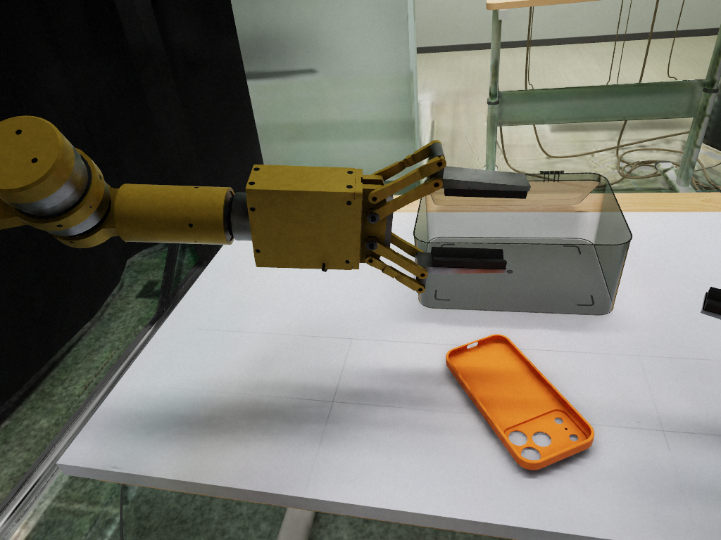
Question: So how far away from us is the orange phone case seen at x=500, y=389 in this picture, in m? Just the number.
Answer: 0.49

Question: Report the depth value at the surface at x=358, y=293. Give it in m. Just the number.
Answer: 0.65

Question: Length of the straight line joining the orange phone case seen at x=500, y=389 and the surface at x=358, y=293, in m? Just the number.
Answer: 0.23

Question: I need to know: is the surface at x=18, y=242 nearer the camera than the surface at x=251, y=77 is?
Answer: yes

Question: How far is the surface at x=129, y=168 from where the picture was taken, in m? Just the number.
Answer: 1.73

Question: Answer this for the image: the surface at x=232, y=512 closer to the camera than the surface at x=156, y=55?
Answer: yes

Question: Compute the depth of the surface at x=5, y=49 in camera coordinates. Give it in m. Just the number.
Answer: 1.22

